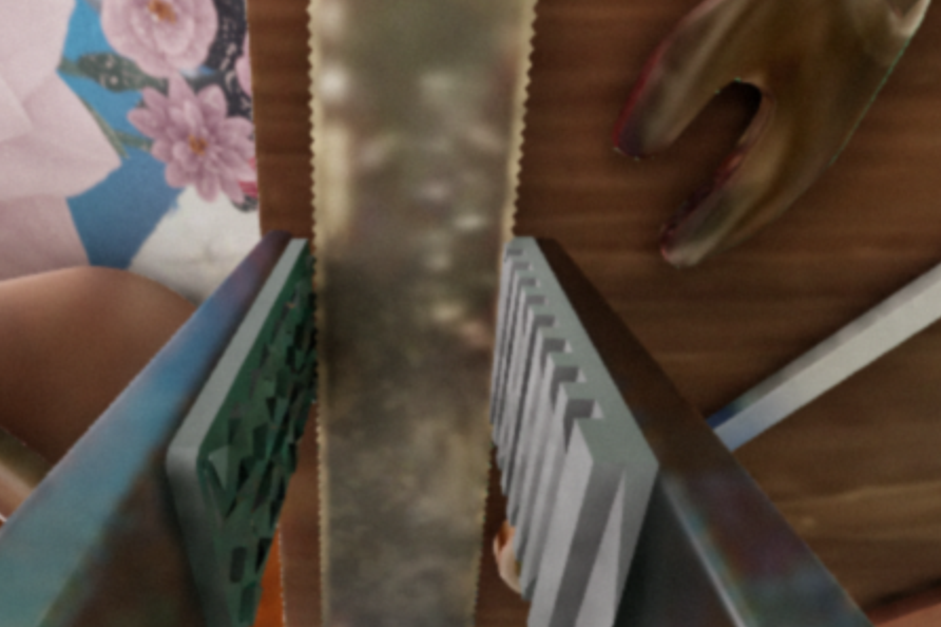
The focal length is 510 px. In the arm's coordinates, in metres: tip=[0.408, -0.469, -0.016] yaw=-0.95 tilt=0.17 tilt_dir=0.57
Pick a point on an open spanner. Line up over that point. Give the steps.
Open spanner: pixel (849, 5)
Where the gripper would land: (409, 266)
Gap right in the image ≈ 0.062 m
Gap up in the image ≈ 0.043 m
Image right, in the arm's axes = (cos(yaw), sin(yaw)) = (cos(-0.95), sin(-0.95)) = (0.582, -0.813)
Image up, in the arm's axes = (-sin(yaw), cos(yaw)) = (0.813, 0.582)
Move = gap right · image right + gap up · image up = 0.062 · (0.582, -0.813) + 0.043 · (0.813, 0.582) = (0.071, -0.025) m
New position = tip + move = (0.408, -0.469) + (0.071, -0.025) = (0.479, -0.494) m
Distance to move = √(0.071² + (-0.025)²) = 0.075 m
Lined up before the move (within 0.02 m)? 0.075 ≥ 0.02, so no
